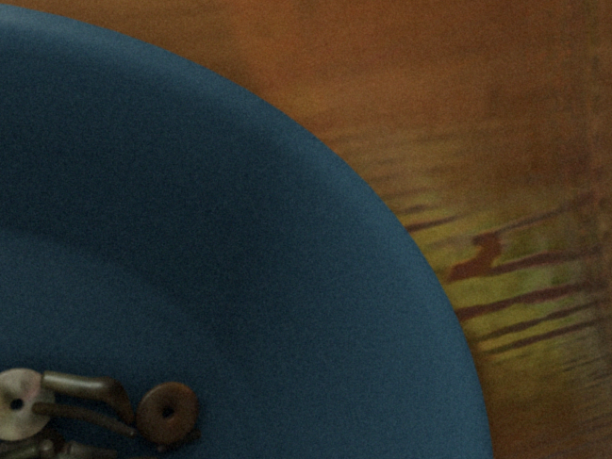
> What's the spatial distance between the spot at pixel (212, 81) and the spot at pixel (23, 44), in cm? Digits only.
3.9
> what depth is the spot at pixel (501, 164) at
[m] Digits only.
0.285
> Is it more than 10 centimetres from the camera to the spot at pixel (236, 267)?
Yep.
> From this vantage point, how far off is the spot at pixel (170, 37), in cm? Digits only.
22.2
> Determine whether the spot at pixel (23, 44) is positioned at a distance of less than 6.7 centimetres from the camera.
Nope.
